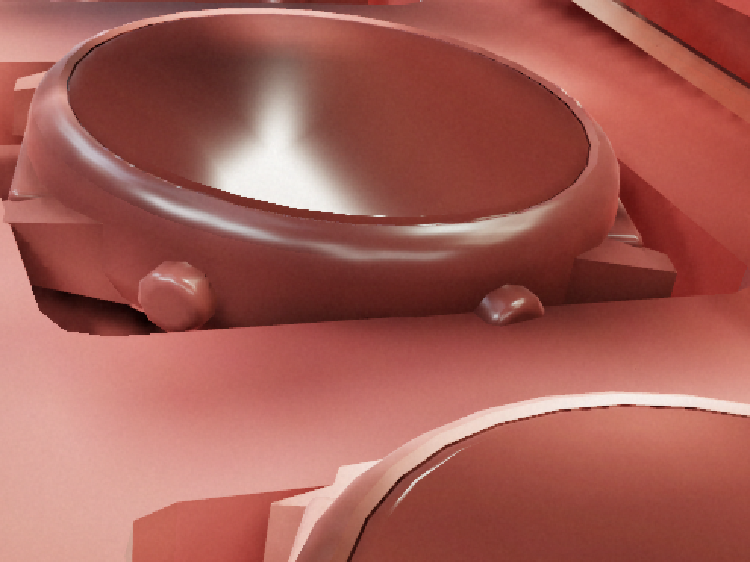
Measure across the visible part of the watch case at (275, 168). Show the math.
Physical size ≈ 4.9 cm
Edges: (13, 173), (617, 162)
Apparent size = √((617 - 13)² + (173 - 162)²) = 604 px
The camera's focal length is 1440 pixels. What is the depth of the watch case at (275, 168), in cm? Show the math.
Depth = focal length × physical size / apparent size = 1440 × 4.9 / 604 = 11.7 cm
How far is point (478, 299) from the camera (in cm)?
10.5
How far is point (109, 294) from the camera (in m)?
0.109
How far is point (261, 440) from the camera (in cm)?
8.8
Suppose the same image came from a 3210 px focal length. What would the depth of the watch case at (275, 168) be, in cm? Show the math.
Depth = focal length × physical size / apparent size = 3210 × 4.9 / 604 = 26.0 cm
